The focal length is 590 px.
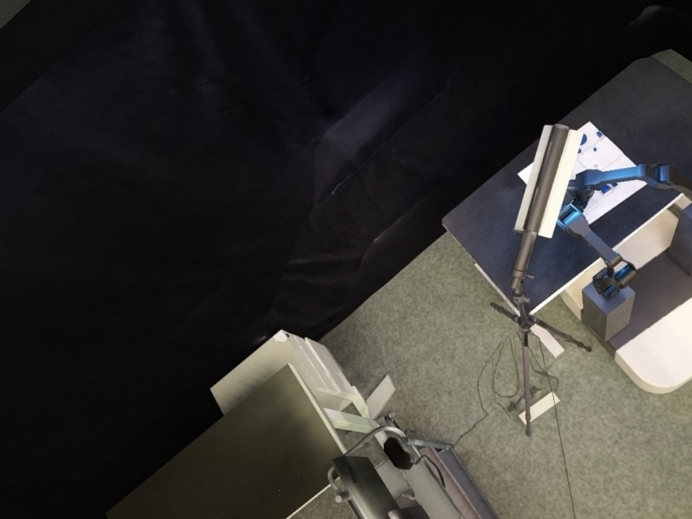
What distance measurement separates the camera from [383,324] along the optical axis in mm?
3617

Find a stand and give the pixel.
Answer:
[558, 157]

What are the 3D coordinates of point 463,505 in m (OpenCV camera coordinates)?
(0.532, 1.116, 2.693)

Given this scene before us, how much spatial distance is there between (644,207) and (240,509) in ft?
7.126

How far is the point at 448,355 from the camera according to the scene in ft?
11.189

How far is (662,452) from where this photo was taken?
2874 mm

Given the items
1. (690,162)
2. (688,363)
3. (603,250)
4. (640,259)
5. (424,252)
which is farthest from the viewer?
(424,252)

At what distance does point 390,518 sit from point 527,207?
1173 millimetres

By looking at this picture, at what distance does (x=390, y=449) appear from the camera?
2427 mm

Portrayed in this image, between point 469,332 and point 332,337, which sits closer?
point 469,332

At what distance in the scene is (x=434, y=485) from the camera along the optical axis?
2447 mm

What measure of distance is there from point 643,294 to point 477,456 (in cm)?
119.2

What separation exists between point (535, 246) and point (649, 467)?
1292mm

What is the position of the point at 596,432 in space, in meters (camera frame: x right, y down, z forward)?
(1.270, 0.876, 3.007)

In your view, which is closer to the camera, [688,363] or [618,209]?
[618,209]

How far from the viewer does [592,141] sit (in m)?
2.594

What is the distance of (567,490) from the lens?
2.972 meters

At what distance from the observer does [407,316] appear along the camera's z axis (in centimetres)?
357.7
